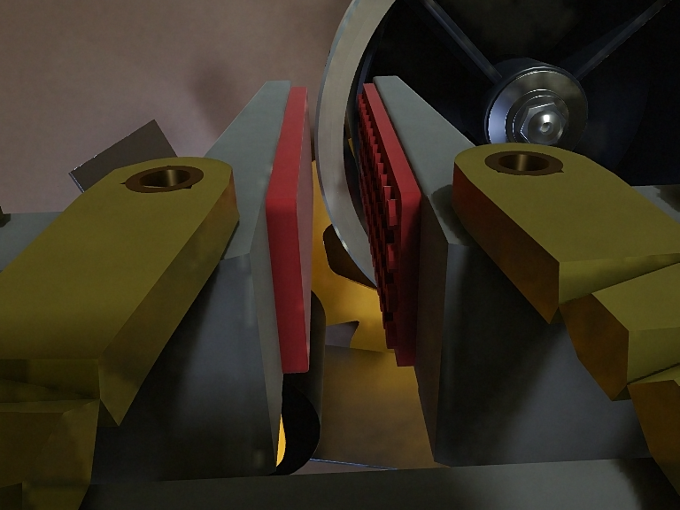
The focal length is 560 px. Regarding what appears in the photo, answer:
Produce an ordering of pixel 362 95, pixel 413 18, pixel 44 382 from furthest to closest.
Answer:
pixel 413 18 > pixel 362 95 > pixel 44 382

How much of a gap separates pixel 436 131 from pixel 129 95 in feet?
0.461

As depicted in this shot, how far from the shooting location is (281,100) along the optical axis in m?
0.088

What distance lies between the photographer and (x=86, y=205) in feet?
0.129

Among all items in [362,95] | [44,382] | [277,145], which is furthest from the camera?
[362,95]

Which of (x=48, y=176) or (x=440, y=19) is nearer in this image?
(x=440, y=19)

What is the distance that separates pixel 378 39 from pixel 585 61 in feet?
0.132

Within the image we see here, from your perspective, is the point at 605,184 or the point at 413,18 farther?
the point at 413,18

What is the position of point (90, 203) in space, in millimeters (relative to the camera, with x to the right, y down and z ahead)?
(-18, -4, 40)

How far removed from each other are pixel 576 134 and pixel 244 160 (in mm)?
75

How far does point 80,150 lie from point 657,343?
19.2cm

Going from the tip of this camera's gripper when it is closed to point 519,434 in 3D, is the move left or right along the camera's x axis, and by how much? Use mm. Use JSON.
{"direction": "right", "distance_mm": 17}

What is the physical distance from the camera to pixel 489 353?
1.82 inches

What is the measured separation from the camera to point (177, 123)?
18.2 centimetres

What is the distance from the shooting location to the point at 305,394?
0.442 ft

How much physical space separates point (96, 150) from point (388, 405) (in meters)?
0.126

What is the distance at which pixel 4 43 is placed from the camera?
0.175m

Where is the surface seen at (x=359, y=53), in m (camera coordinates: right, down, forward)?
(0.003, -0.035, 0.097)

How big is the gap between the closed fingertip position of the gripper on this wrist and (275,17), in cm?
8.8

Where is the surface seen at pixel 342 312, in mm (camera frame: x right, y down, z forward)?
(1, 20, 189)

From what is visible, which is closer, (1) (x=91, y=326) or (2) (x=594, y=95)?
(1) (x=91, y=326)

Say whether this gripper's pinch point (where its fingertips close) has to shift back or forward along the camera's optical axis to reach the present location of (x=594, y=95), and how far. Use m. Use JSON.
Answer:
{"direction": "forward", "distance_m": 0.024}

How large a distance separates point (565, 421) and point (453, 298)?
0.017 m

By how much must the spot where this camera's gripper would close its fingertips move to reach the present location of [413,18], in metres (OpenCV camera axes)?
(0.017, -0.032, 0.018)

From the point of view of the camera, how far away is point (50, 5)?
171 millimetres

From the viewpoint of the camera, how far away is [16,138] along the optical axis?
7.21 inches

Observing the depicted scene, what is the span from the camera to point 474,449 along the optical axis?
0.051 m
